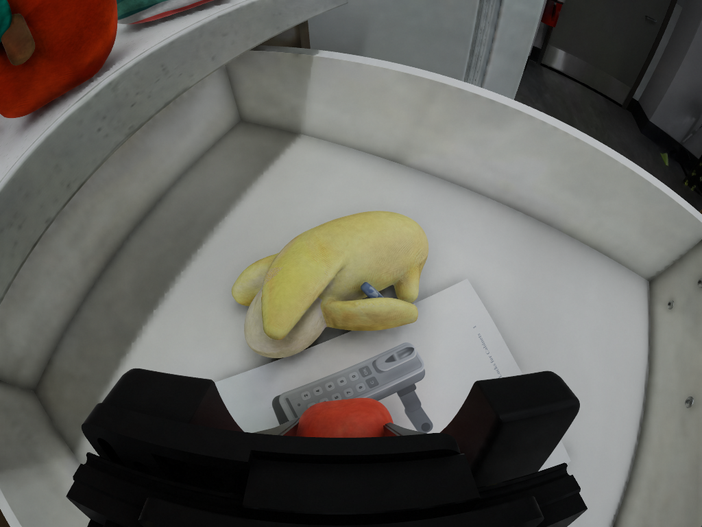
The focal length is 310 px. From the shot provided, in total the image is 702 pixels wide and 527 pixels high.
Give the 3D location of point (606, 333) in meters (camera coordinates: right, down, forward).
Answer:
(0.208, 0.057, 0.186)

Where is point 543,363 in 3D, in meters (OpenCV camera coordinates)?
(0.135, 0.070, 0.179)

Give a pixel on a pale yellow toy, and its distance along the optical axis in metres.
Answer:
(275,286), 0.142 metres

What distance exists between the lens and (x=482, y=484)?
0.05m

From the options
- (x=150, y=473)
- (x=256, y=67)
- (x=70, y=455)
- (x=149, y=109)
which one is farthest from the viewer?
(x=256, y=67)

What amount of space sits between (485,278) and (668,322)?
186 millimetres

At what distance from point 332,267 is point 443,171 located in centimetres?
15.9

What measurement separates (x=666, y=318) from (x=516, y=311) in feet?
0.53

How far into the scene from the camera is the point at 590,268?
0.706 ft

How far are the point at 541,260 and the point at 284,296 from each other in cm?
20.5

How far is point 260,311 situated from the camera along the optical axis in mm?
157

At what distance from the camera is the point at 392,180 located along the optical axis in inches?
10.28

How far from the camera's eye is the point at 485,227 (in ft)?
0.77

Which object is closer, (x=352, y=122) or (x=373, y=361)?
(x=373, y=361)

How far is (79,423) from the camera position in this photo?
152mm

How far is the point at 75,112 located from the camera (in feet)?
0.24

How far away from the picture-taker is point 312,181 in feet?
0.86

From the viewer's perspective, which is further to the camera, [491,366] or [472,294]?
[472,294]
